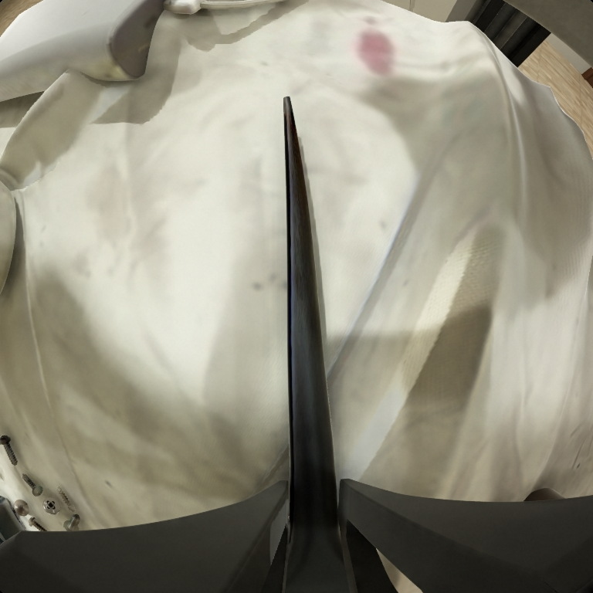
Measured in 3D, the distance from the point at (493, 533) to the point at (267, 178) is 8.6cm.
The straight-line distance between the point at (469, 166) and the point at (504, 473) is 11.0cm.
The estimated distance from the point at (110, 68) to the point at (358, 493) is 14.2cm.
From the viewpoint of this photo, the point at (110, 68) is 6.0cm away.
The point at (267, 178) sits 7.5cm from the camera.
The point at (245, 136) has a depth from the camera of 7.6cm.
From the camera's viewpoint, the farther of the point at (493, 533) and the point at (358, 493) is the point at (358, 493).
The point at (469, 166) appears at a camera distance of 6.7cm.
